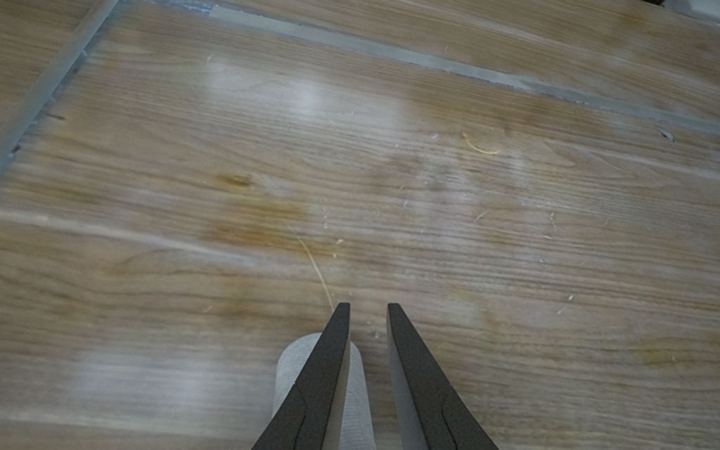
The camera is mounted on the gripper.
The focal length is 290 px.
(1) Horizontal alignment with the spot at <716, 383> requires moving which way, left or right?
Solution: right
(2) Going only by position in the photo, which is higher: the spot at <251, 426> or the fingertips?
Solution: the fingertips
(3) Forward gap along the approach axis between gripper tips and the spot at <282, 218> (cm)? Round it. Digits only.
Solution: 12
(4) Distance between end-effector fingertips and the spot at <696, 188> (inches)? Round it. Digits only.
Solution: 17
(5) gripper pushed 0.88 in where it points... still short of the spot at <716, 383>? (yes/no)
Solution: yes
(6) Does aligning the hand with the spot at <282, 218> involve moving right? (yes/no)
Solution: no
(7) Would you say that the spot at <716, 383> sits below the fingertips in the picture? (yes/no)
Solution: yes
